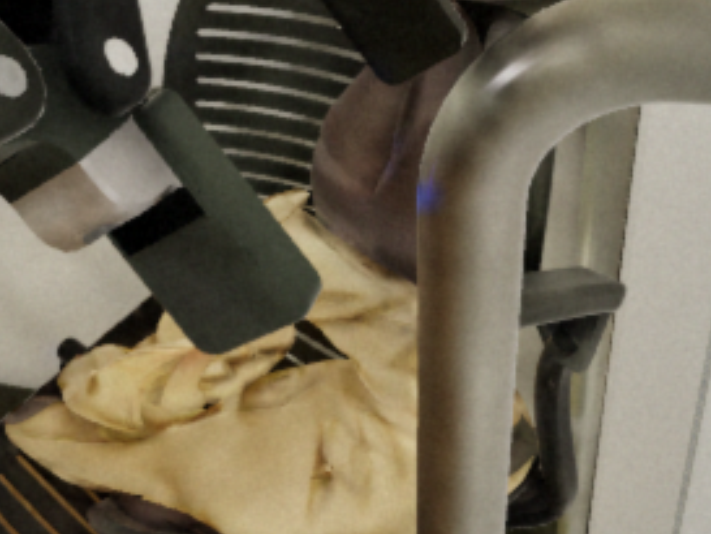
### What distance separates the point at (40, 506) from the camera, in cm? Digits only.
94.2

### Would the point at (563, 303) be more than 46 cm from the camera in this shot?
yep

### For the point at (428, 35) and the point at (561, 316), which is farther from the camera?
point at (561, 316)

### Depth reading at the point at (126, 235), in cm? Digits only.
14.8

### What's the depth of the point at (436, 71) in this frame, in cm? Digits only.
81.4

### What is the distance between the camera and the point at (256, 392), in cm? Digits only.
96.3

